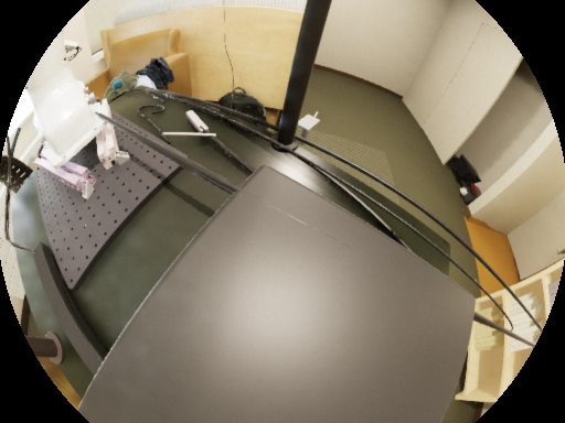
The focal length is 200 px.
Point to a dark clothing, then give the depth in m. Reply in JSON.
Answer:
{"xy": [158, 65], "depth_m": 0.628}

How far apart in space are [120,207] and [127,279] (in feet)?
0.369

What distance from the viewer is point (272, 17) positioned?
2.452 feet

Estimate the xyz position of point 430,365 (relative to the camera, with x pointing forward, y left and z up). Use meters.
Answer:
(0.120, -0.157, -0.163)

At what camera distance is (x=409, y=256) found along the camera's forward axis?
18.5 centimetres

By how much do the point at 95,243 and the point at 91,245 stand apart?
0.034 ft

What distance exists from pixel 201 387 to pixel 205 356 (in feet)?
0.093

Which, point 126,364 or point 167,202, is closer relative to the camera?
point 126,364

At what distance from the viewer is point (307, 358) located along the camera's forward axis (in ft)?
0.405

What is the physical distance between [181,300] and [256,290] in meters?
0.062

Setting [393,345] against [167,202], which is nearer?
[393,345]

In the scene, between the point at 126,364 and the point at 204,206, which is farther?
the point at 204,206

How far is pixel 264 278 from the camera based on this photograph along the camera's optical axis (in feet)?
0.503

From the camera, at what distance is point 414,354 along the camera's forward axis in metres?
0.128

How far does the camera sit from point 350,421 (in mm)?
92

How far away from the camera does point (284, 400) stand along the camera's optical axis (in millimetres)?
102

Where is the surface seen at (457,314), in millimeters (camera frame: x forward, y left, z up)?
(152, -217, -128)

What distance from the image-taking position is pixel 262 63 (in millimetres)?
1028
